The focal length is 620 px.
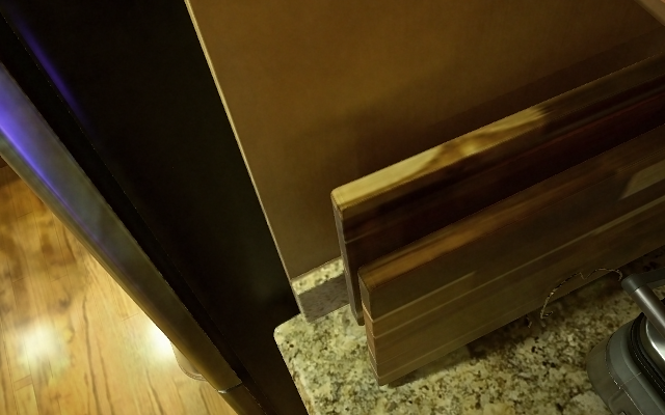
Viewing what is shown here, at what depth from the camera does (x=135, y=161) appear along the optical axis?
1.721 feet

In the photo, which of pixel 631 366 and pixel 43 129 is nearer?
pixel 43 129

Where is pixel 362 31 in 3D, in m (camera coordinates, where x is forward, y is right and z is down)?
(0.499, 0.024, -0.142)

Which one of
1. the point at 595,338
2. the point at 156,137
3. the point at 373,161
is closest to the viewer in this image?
the point at 156,137

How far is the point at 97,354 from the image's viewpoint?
1806 millimetres

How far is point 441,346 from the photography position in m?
0.746

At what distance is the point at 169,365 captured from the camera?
1.767 meters

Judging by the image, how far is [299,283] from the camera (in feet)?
2.528

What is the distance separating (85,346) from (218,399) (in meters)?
0.450

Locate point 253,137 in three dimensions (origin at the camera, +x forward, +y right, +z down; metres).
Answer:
(0.539, -0.069, -0.061)

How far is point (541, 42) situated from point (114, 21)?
0.415 m

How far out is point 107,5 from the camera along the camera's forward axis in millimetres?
404

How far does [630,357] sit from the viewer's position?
0.704m

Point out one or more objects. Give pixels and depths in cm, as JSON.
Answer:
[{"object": "brown wooden cutting board", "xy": [413, 322], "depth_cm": 63.0}, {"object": "steel fridge door", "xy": [57, 190], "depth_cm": 51.4}]

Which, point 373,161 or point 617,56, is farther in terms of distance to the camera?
point 617,56

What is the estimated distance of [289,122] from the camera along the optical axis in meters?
0.545

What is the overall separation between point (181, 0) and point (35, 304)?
1.752m

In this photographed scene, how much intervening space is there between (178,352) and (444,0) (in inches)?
34.19
